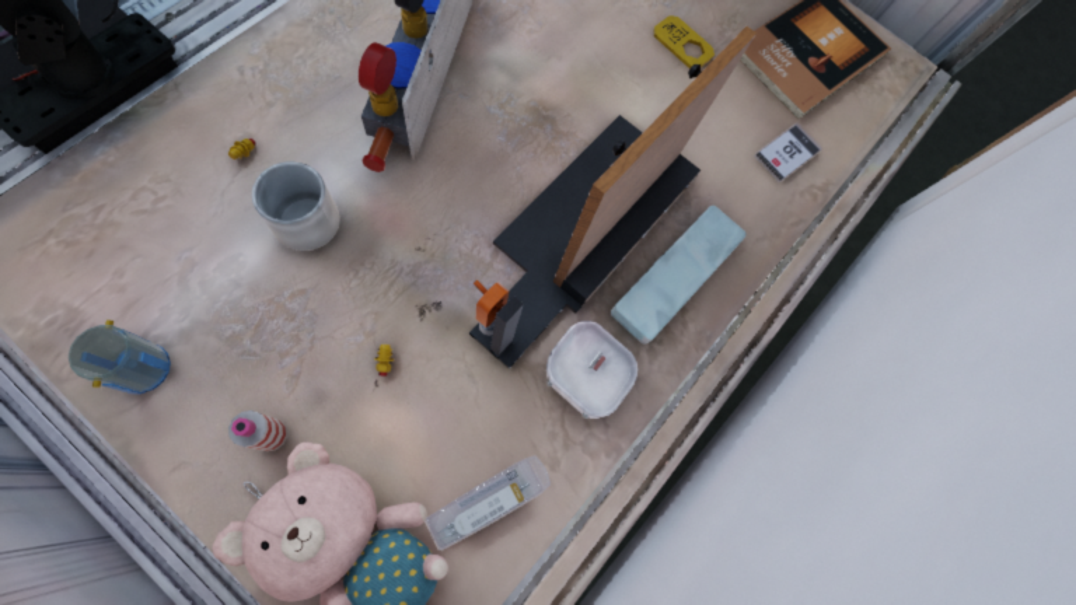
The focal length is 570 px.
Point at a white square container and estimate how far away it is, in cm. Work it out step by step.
Position in the image: (576, 363)
Edge pixels: (559, 341), (623, 400)
Span in the image = √((623 − 559)² + (400 − 341)²) = 87 px
True span ≈ 9.1 cm
Distance = focal length × true span / span in the image = 570 × 9.1 / 87 = 59.6 cm
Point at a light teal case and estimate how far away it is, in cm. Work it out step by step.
Position in the image: (702, 242)
Edge pixels: (659, 257), (696, 289)
Span in the image = √((696 − 659)² + (289 − 257)²) = 49 px
True span ≈ 5.7 cm
Distance = focal length × true span / span in the image = 570 × 5.7 / 49 = 66.3 cm
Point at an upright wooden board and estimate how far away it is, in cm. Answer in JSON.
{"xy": [596, 195], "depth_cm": 46.4}
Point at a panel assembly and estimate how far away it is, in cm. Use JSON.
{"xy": [408, 108], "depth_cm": 61.3}
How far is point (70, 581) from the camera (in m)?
0.490
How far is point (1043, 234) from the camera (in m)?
0.437
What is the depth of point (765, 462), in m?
0.525
